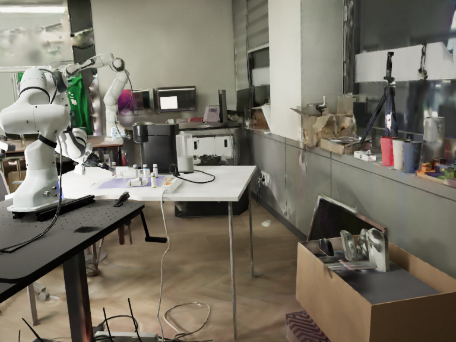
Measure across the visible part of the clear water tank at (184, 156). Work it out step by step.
Real span: about 22.4 cm
Edge pixels: (183, 133), (186, 171)
Span in the image = sqrt((186 - 183)^2 + (171 - 133)^2) = 38 px
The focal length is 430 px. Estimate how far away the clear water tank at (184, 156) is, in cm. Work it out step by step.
Depth = focal length * real span / span in the image = 430 * 22.4 / 38 = 253.5 cm
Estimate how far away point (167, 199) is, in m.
2.061
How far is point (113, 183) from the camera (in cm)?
240.2
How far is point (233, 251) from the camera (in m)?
2.091
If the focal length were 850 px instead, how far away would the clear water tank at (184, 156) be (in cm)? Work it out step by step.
Depth = focal length * real span / span in the image = 850 * 22.4 / 38 = 501.1 cm
